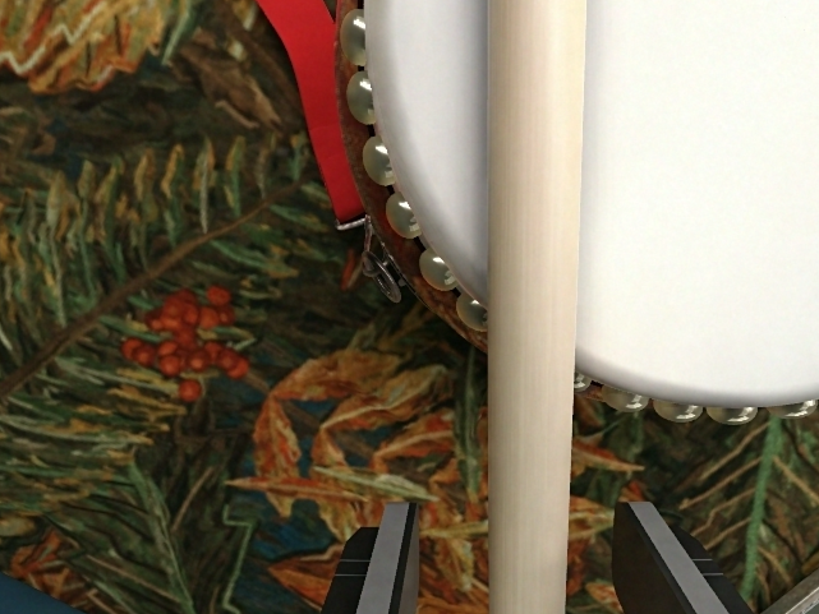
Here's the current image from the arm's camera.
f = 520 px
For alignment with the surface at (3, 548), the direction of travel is left.
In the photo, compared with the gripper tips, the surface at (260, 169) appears higher.
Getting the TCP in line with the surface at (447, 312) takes 0.02 m left and 0.05 m up.
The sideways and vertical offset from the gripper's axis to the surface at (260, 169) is 0.09 m left and 0.09 m up.
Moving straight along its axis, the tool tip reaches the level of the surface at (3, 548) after 0.11 m.
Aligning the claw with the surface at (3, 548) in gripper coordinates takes 0.22 m left and 0.08 m down.
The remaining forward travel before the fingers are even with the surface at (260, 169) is 0.11 m.
